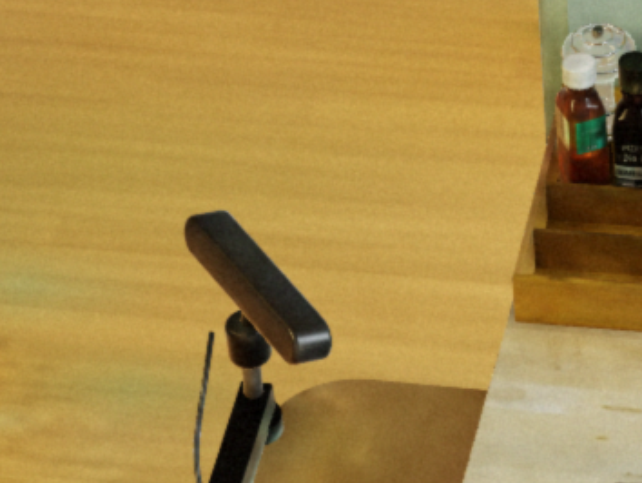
What distance separates the surface at column 579, row 384 from the camera?
(a) 3.14 m
(b) 1.51 m
Answer: a
the depth at the surface at column 245, row 423?
(a) 8.46 m
(b) 2.74 m
(c) 4.81 m
Answer: b
how far away is the surface at column 506, row 73 from the camera in this shot
(a) 4.93 m
(b) 2.14 m
(c) 3.24 m
Answer: a
Need depth of the surface at column 499, row 267 from the camera.
(a) 4.64 m
(b) 2.34 m
Answer: a
How far away does the surface at column 167, row 315 sit from the point where this was shot?
(a) 21.85 m
(b) 10.05 m
(c) 2.13 m
(d) 4.62 m
Answer: d
What is the depth value of the surface at column 28, row 333?
(a) 3.28 m
(b) 4.62 m
Answer: b
Distance of the surface at column 311, row 137 from the lens?
(a) 4.86 m
(b) 2.68 m
Answer: a
